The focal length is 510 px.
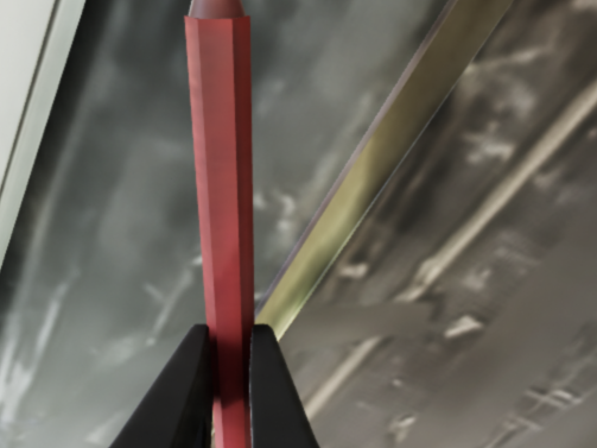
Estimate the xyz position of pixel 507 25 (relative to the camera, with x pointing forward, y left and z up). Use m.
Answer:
(0.109, -0.043, 0.041)

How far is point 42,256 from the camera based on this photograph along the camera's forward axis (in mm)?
131

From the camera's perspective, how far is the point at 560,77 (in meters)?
0.11

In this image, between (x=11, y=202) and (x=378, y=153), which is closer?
(x=11, y=202)

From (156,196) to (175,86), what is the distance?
2.8 cm

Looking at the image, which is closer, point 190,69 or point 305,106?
point 190,69

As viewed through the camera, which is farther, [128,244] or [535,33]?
[128,244]

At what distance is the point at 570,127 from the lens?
12.0cm

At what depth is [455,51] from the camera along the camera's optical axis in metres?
0.12

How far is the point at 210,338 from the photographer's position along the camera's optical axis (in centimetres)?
8.8

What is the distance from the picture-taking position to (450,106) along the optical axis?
0.12m

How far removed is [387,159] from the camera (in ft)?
0.42

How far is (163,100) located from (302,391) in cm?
9.4

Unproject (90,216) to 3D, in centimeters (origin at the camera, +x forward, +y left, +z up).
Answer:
(12.6, 5.3, 0.2)

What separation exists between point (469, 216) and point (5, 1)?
0.11 metres

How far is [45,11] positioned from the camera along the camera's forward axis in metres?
0.09

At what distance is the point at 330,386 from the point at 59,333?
8.1 centimetres
